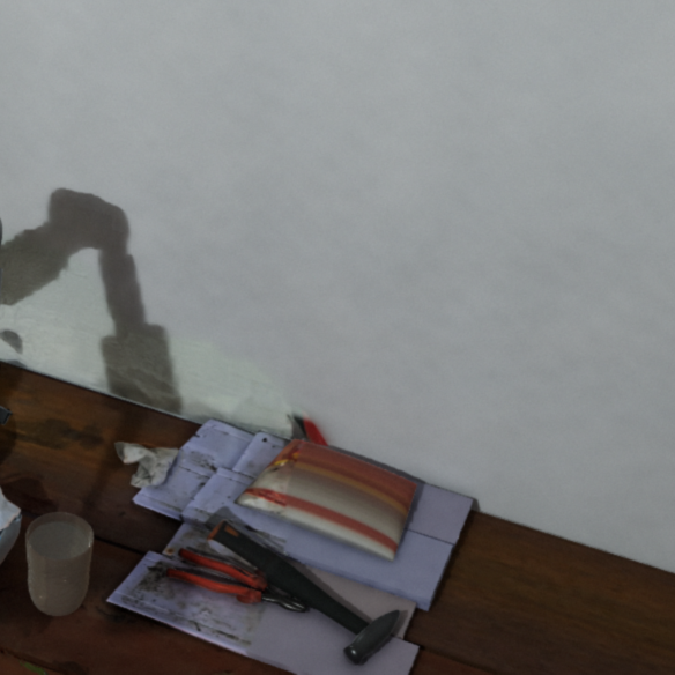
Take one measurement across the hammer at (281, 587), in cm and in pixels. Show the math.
True size ~ 27.0 cm
Edge pixels: (220, 554), (382, 641)
Apparent size = sqrt((382 - 220)**2 + (641 - 554)**2) = 184 px
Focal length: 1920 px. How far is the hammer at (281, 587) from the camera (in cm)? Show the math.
Depth = focal length * true size / apparent size = 1920 * 27.0 / 184 = 281.7 cm
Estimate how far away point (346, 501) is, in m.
2.792
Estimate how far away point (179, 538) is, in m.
2.765
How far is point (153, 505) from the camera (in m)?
2.817
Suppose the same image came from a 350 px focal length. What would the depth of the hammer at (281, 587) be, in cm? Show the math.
Depth = focal length * true size / apparent size = 350 * 27.0 / 184 = 51.4 cm
